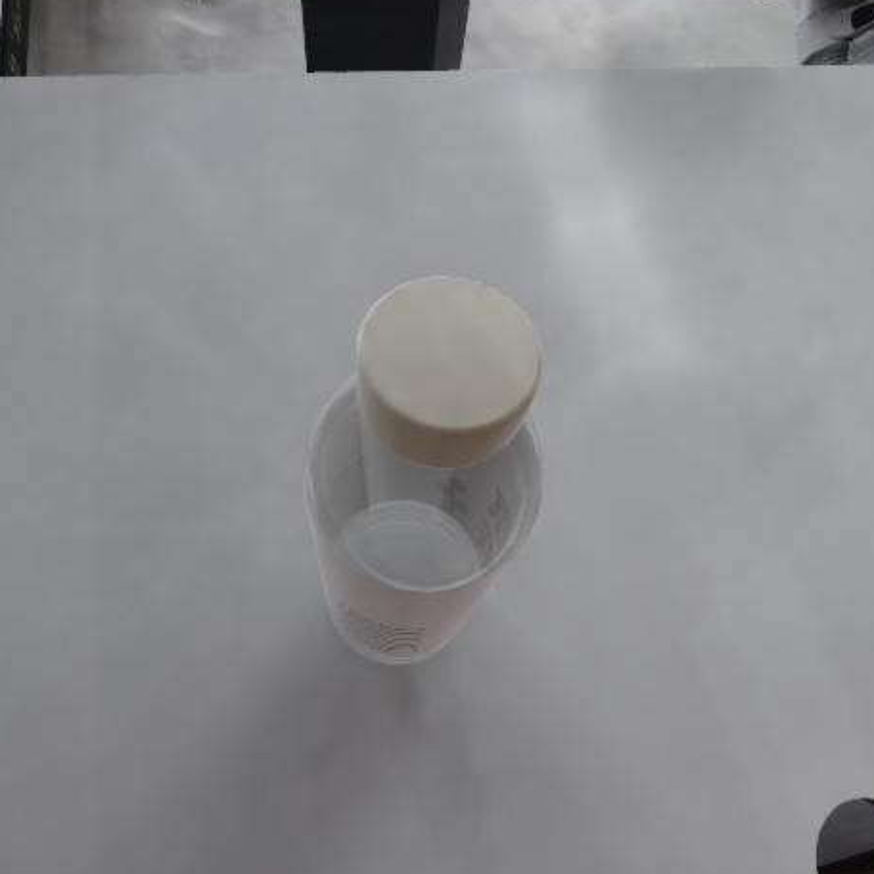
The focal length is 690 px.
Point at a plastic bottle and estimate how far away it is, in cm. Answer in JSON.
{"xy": [407, 577], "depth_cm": 17.8}
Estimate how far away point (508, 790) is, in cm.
31.4
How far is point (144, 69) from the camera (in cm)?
146.8
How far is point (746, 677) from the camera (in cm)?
35.2
